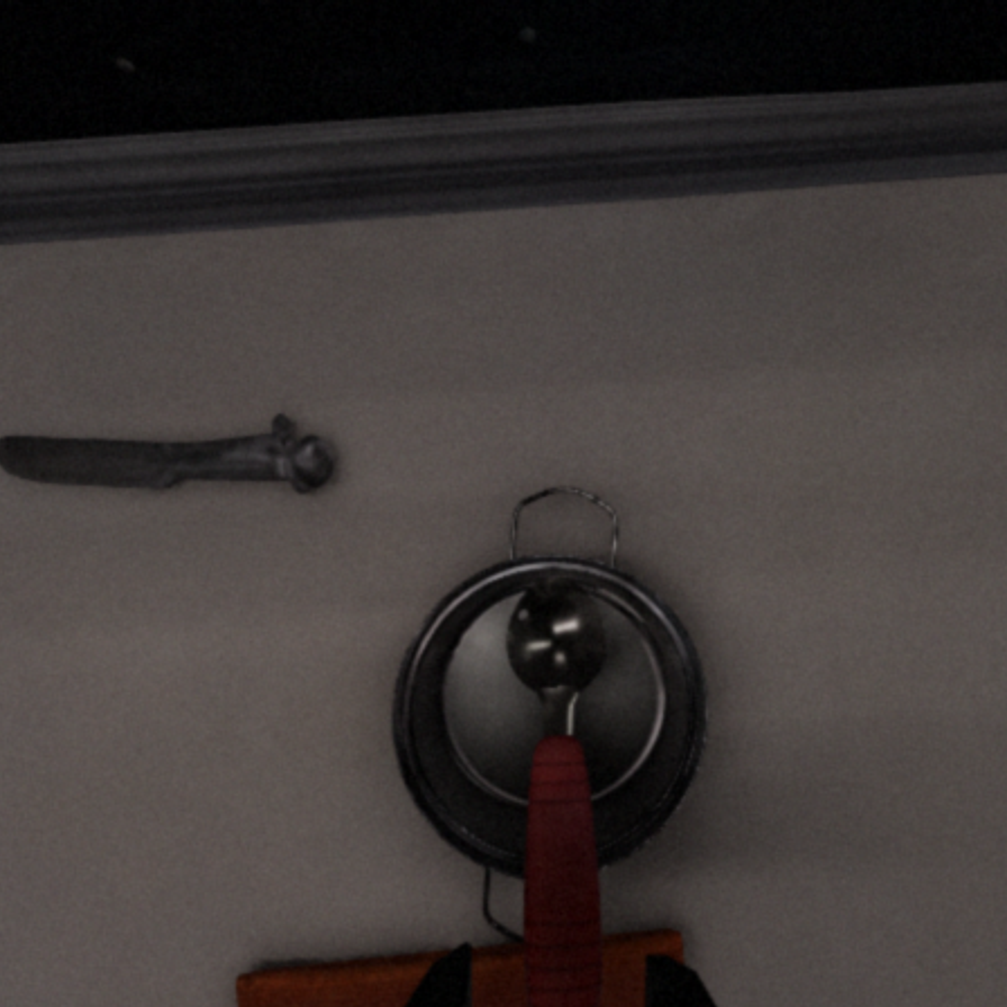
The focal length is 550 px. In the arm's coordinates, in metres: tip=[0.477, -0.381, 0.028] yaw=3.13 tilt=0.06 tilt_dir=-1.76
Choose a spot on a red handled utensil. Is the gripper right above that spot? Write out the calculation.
Red handled utensil: pixel (560, 897)
Where the gripper would land: (560, 906)
Offset right in the image: about 0.000 m
Offset up in the image: about 0.002 m
Image right, in the arm's axes = (cos(yaw), sin(yaw)) = (cos(3.13), sin(3.13)) = (-1.000, 0.012)
Image up, in the arm's axes = (-sin(yaw), cos(yaw)) = (-0.012, -1.000)
Move = offset right * image right + offset up * image up = 0.000 * (-1.000, 0.012) + 0.002 * (-0.012, -1.000) = (0.000, -0.002) m
Target = tip + move = (0.477, -0.381) + (0.000, -0.002) = (0.477, -0.383) m
Length of the move = sqrt(0.000^2 + (-0.002)^2) = 0.002 m
Lined up (within 0.02 m)? 0.002 < 0.02, so yes
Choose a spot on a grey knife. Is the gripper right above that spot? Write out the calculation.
Grey knife: pixel (167, 466)
Where the gripper would land: (560, 906)
Offset right in the image: about -0.145 m
Offset up in the image: about 0.134 m
Image right, in the arm's axes = (cos(yaw), sin(yaw)) = (cos(3.13), sin(3.13)) = (-1.000, 0.012)
Image up, in the arm's axes = (-sin(yaw), cos(yaw)) = (-0.012, -1.000)
Move = offset right * image right + offset up * image up = -0.145 * (-1.000, 0.012) + 0.134 * (-0.012, -1.000) = (0.143, -0.136) m
Target = tip + move = (0.477, -0.381) + (0.143, -0.136) = (0.620, -0.517) m
Length of the move = sqrt(0.143^2 + (-0.136)^2) = 0.197 m
Lined up (within 0.02 m)? 0.197 >= 0.02, so no
